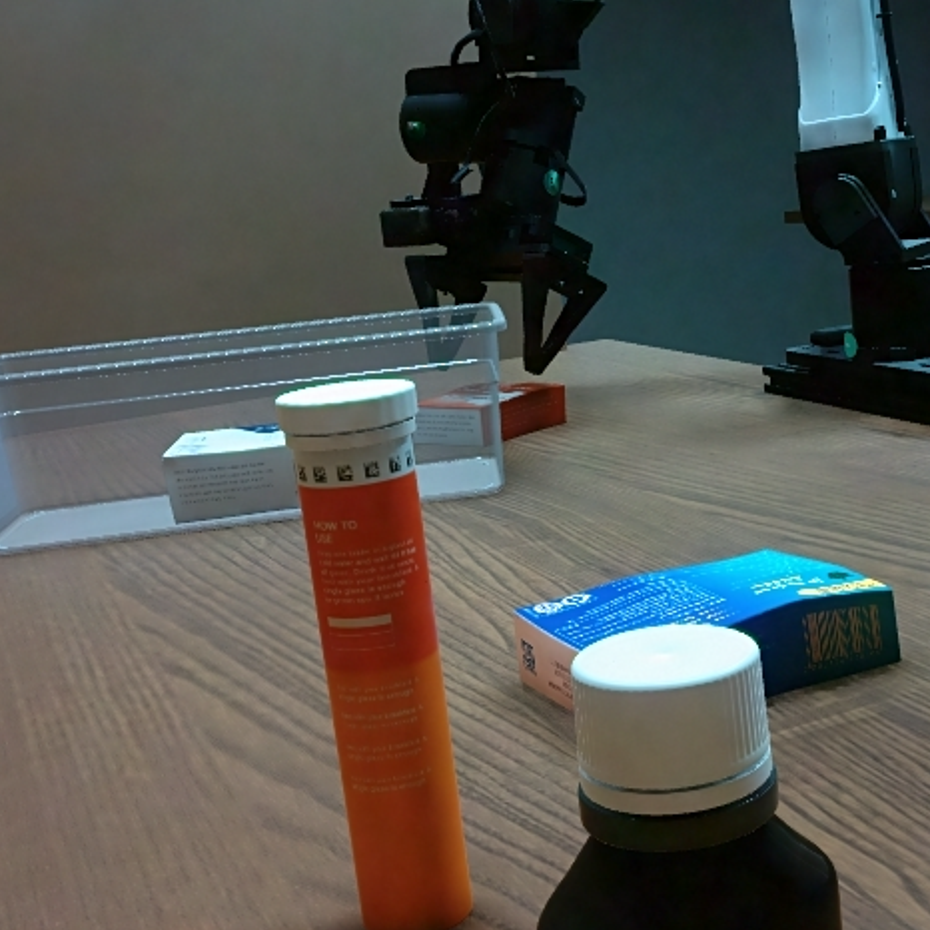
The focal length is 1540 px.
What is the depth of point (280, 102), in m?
1.356
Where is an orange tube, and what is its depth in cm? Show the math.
Pixel: (418, 893)
Edges: (329, 698), (442, 682)
Apparent size = √((442 − 329)² + (698 − 682)²) = 114 px
Actual size ≈ 2.7 cm
Depth = focal length × actual size ÷ apparent size = 1540 × 2.7 ÷ 114 = 36.5 cm
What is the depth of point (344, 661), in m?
0.369
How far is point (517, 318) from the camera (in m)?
1.488
